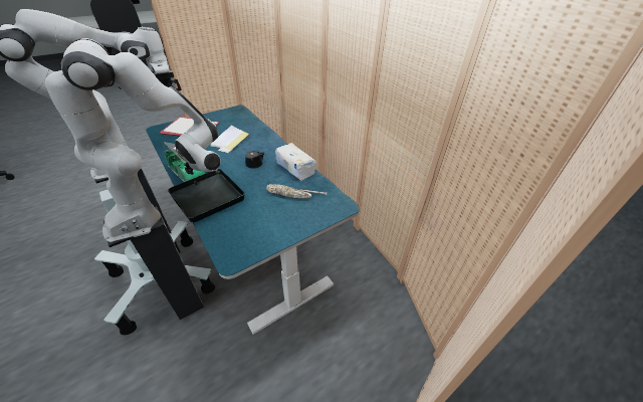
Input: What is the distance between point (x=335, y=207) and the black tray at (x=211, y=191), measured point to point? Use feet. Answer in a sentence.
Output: The direct distance between point (x=335, y=207) and the black tray at (x=211, y=191) works out to 2.0 ft.
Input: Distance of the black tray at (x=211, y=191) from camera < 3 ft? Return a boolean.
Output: False
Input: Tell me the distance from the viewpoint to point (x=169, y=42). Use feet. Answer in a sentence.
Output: The distance between the lens and point (x=169, y=42) is 7.5 ft.
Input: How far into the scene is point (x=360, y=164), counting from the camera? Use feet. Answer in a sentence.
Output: The scene depth at point (x=360, y=164) is 6.4 ft.
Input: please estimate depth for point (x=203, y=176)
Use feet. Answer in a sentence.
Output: Seen from the camera, point (x=203, y=176) lies at a depth of 5.0 ft.
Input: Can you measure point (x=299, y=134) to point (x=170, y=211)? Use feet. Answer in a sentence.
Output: Between point (x=299, y=134) and point (x=170, y=211), the distance is 4.0 ft.
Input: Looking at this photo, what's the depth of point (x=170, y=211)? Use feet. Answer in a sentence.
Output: Seen from the camera, point (x=170, y=211) lies at a depth of 7.8 ft.
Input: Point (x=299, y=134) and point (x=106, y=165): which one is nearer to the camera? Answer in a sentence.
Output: Of point (x=299, y=134) and point (x=106, y=165), the shallower in depth is point (x=106, y=165).
